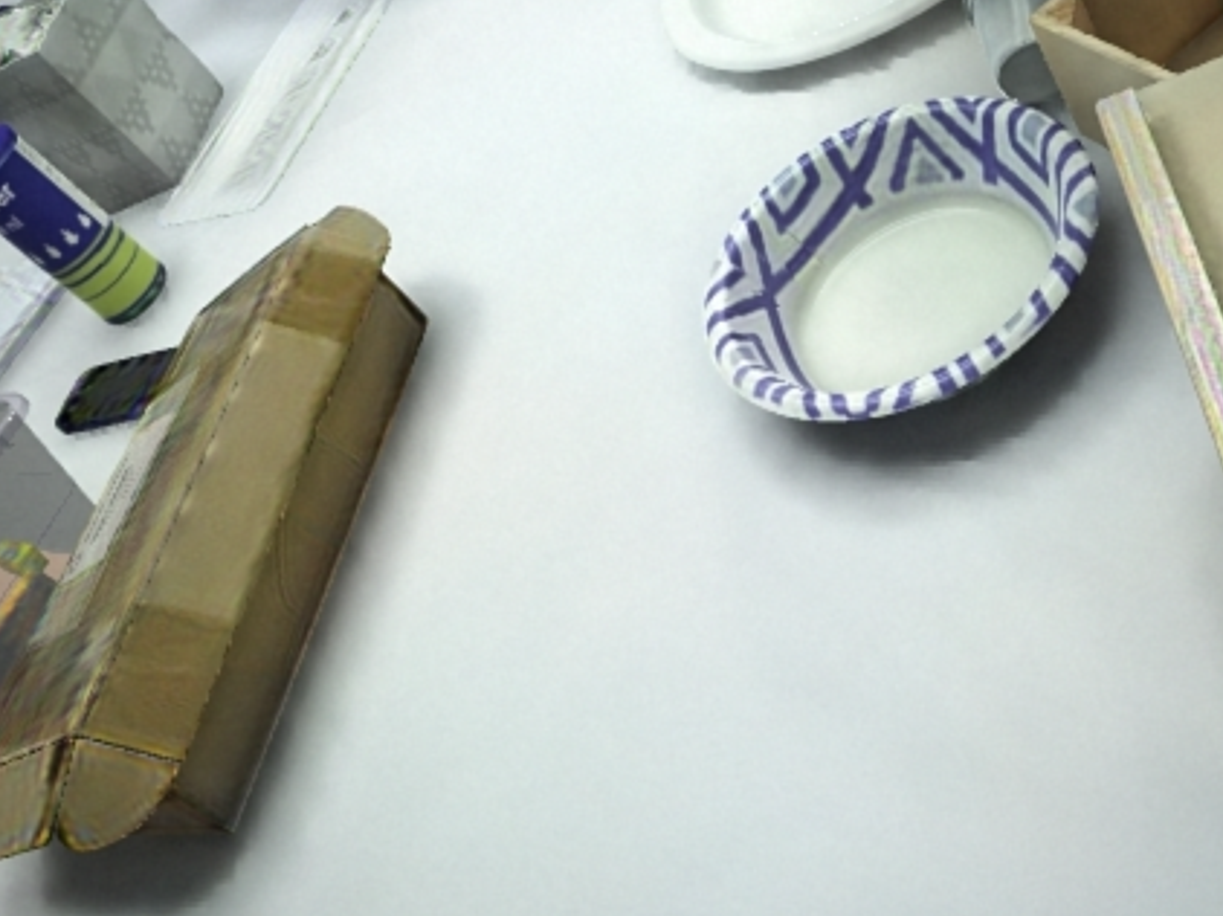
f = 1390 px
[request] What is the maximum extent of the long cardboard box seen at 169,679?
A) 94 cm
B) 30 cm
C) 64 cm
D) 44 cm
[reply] B
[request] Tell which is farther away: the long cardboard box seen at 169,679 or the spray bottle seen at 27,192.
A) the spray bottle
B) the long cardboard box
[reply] A
